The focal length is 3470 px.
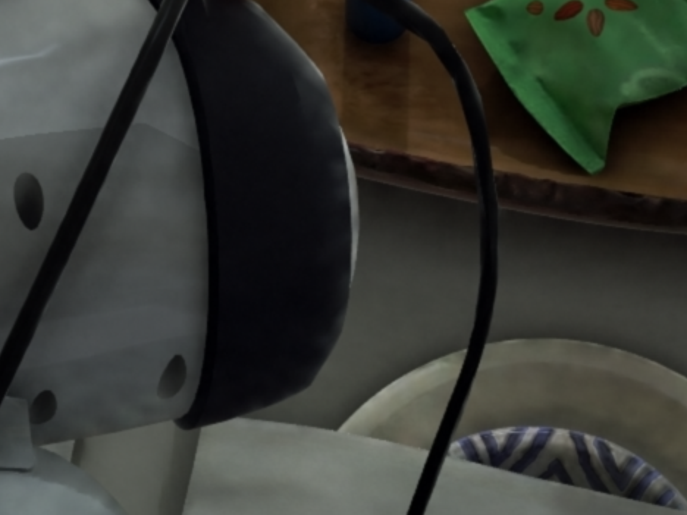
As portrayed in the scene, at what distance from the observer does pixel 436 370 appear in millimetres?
1469

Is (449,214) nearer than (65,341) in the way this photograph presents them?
No

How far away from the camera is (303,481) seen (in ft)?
4.670

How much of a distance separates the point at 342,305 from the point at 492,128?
0.675 m

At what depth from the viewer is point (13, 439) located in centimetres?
80.8

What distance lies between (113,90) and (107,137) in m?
0.040

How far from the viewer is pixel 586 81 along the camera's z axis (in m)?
1.498

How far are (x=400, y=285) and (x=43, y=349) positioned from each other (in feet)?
2.297

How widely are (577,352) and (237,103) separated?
0.666 metres

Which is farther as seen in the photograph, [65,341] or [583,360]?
[583,360]

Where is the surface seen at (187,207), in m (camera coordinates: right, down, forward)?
(-0.037, -0.012, 0.814)

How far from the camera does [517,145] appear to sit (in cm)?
150.8

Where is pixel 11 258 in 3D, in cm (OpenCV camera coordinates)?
(-7.7, 0.0, 79.9)

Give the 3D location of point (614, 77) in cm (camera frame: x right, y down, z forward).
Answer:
(11.7, -7.8, 149.7)

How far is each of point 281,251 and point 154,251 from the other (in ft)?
0.101

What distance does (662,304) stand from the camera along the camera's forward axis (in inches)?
59.08

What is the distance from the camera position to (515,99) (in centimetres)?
151.7

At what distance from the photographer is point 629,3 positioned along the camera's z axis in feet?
4.953

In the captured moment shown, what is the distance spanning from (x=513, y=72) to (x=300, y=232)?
2.268 feet

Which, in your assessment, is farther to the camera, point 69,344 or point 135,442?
point 135,442

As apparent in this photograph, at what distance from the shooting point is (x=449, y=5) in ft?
5.032
